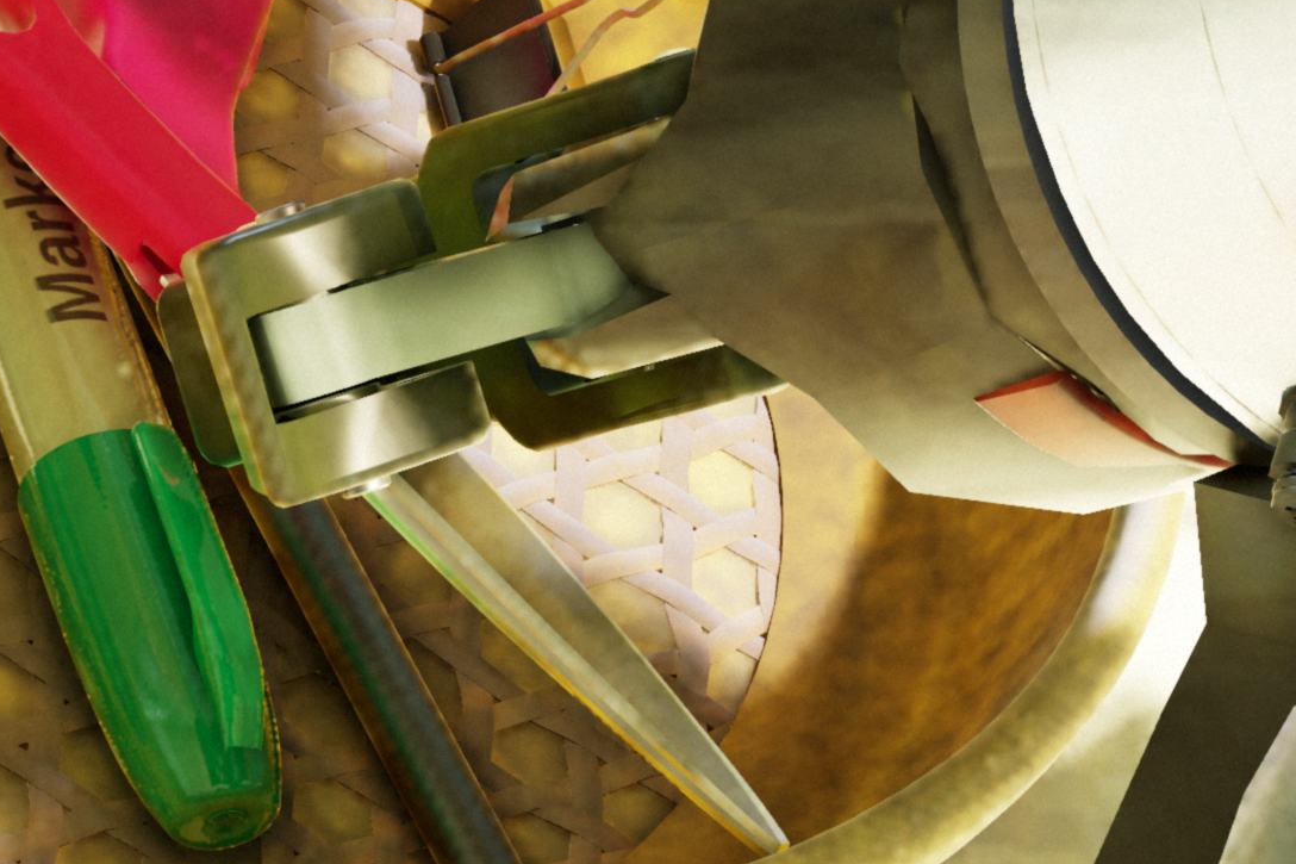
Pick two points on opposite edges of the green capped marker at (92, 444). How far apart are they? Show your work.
True span ≈ 1.9 cm
Edge pixels: (15, 474), (169, 416)
Apparent span = √((169 - 15)² + (474 - 416)²) = 165 px
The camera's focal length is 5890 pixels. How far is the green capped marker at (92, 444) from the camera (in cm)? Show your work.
Depth = focal length · true span / apparent span = 5890 · 1.9 / 165 = 67.8 cm
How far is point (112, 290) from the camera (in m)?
0.697
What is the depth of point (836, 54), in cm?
53.5
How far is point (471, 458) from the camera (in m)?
0.720
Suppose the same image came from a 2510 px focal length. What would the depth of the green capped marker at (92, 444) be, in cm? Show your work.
Depth = focal length · true span / apparent span = 2510 · 1.9 / 165 = 28.9 cm
